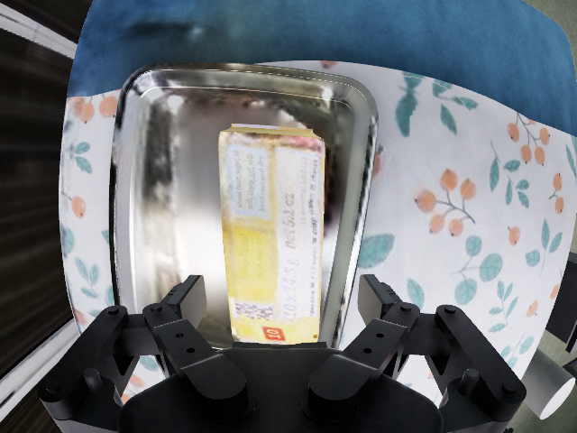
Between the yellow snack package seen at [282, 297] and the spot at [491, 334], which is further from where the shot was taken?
spot at [491, 334]

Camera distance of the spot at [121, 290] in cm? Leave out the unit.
20.9

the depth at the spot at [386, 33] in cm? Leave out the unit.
19.2

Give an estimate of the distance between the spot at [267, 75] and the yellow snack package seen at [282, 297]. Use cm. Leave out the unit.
16.5

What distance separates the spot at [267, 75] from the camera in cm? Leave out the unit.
18.2

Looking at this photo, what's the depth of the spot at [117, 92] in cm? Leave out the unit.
19.3

